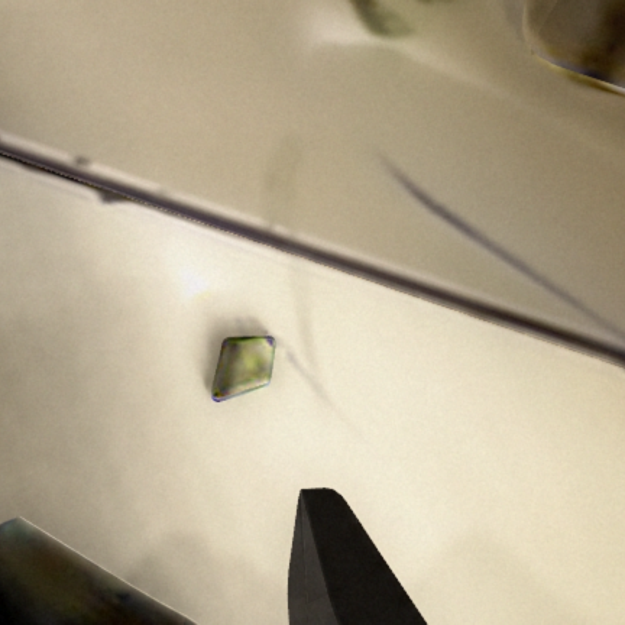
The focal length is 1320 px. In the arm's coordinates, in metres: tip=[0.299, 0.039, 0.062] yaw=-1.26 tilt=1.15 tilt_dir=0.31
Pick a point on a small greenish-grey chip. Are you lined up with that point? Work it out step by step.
Small greenish-grey chip: at (255, 372)
Going straight down, the gripper lands at: (128, 605)
Error right in the image ≈ 0.015 m
Error up in the image ≈ 0.027 m
Image right, in the arm's axes = (cos(yaw), sin(yaw)) = (cos(-1.26), sin(-1.26)) = (0.306, -0.952)
Image up, in the arm's axes = (-sin(yaw), cos(yaw)) = (0.952, 0.306)
Move = error right × image right + error up × image up = 0.015 × (0.306, -0.952) + 0.027 × (0.952, 0.306) = (0.030, -0.006) m
Goal = tip + move = (0.299, 0.039) + (0.030, -0.006) = (0.329, 0.033) m
Length of the move = √(0.030² + (-0.006)²) = 0.031 m
Lined up (within 0.02 m)? 0.031 ≥ 0.02, so no
